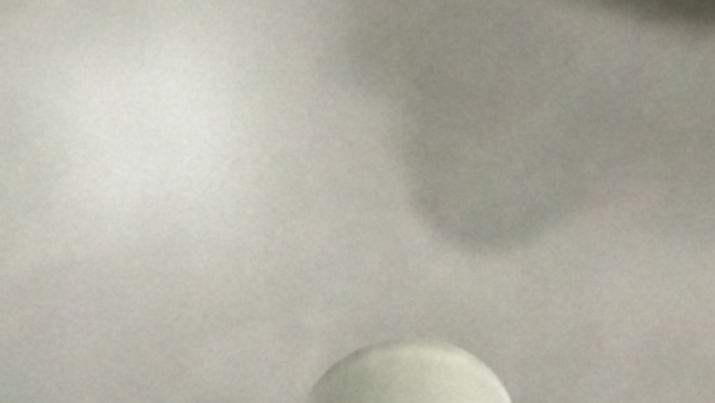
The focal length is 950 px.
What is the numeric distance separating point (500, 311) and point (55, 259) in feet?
0.35

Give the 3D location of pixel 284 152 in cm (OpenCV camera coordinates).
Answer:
(-1.6, -1.1, 21.4)

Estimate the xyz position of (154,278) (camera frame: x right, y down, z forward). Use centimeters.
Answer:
(-4.8, 1.8, 22.6)

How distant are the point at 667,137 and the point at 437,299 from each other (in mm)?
66

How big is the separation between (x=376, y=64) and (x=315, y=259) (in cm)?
4.9

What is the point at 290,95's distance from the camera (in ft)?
0.68

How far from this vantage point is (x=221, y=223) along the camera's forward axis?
0.22 m

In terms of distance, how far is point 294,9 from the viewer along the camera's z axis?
20.1 cm

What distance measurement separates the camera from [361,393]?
142mm

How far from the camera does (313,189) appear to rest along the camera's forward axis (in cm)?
21.7

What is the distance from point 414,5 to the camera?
20.0cm

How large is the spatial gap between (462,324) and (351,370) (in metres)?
0.08

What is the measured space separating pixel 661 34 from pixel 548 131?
0.104 feet

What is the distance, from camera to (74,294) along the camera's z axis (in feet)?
0.75

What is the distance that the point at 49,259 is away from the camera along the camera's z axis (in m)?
0.23

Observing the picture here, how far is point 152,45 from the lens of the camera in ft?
0.67

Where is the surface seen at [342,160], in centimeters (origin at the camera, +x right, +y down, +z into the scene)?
(-0.3, -0.9, 21.4)
